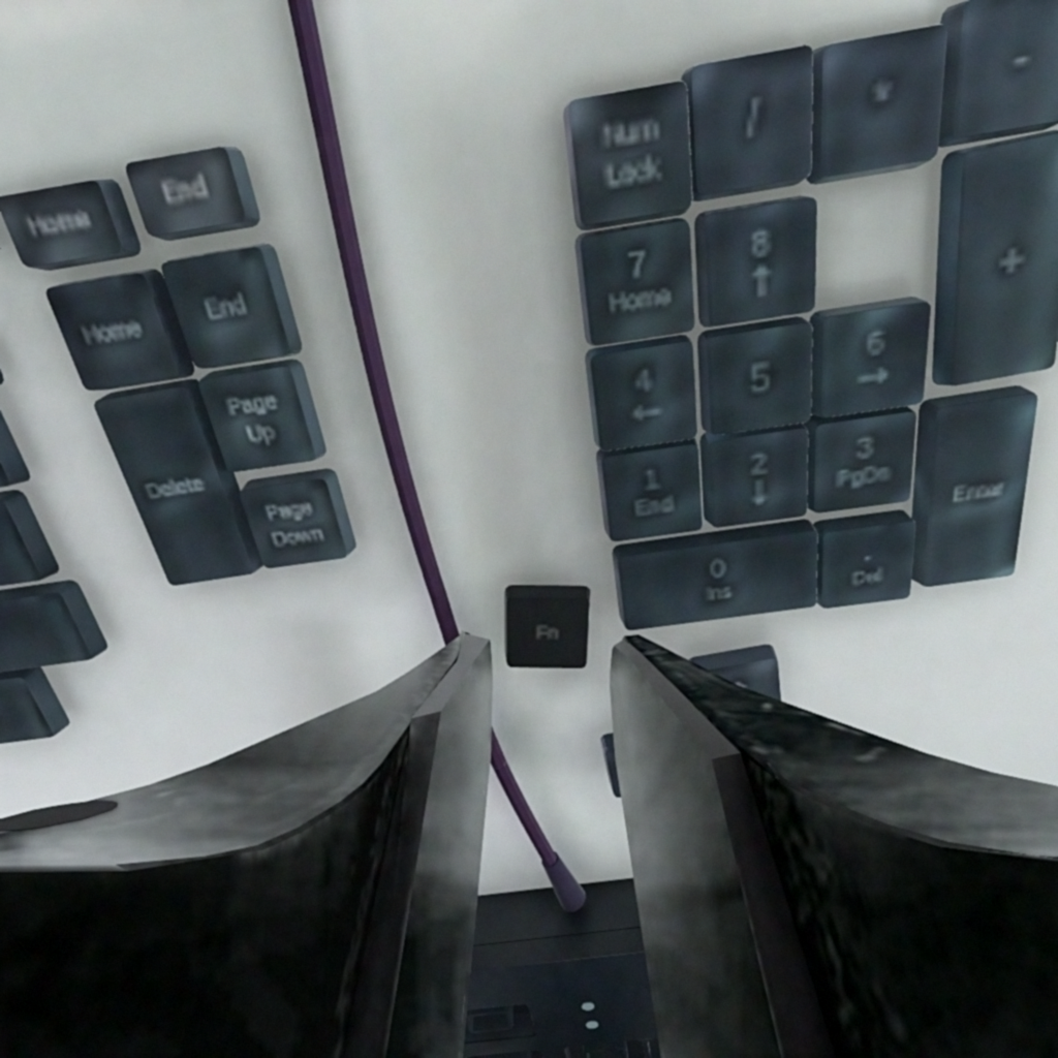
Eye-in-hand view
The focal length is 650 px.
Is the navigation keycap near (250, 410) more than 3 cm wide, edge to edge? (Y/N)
N
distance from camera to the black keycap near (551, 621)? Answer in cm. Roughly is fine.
12 cm
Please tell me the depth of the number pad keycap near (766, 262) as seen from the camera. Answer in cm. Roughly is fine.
9 cm
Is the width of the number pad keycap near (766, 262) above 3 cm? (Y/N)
N
